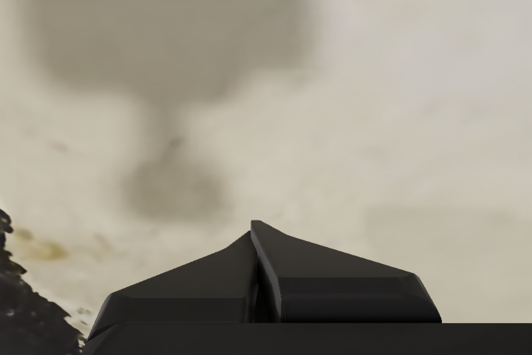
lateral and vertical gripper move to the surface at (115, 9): left: 5 cm, then up: 6 cm
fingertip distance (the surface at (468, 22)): 12 cm
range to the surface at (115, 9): 18 cm
